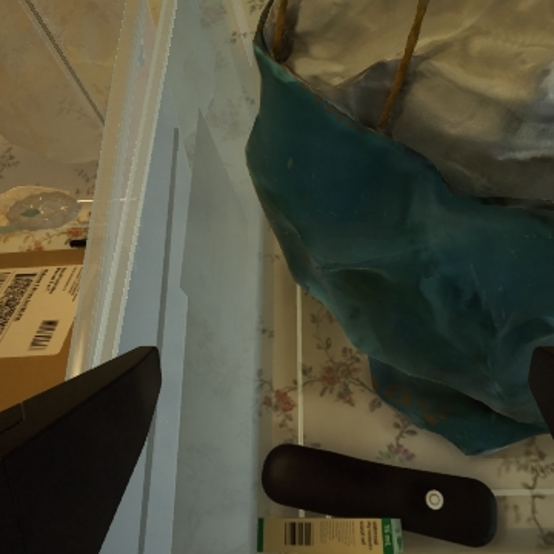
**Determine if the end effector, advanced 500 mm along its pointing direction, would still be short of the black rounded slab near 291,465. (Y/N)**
N

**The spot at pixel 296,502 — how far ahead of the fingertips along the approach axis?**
209 mm

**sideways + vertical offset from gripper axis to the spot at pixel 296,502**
11 mm to the left; 245 mm down

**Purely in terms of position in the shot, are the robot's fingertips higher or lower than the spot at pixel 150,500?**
higher

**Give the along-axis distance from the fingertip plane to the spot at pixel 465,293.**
102 mm

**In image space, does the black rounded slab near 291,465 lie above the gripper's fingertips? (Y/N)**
N

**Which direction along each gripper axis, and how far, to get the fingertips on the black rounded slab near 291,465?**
15 mm to the left; 224 mm down; 227 mm forward

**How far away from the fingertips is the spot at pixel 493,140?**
119 mm

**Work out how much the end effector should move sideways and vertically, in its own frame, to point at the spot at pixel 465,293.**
64 mm to the right; 20 mm down

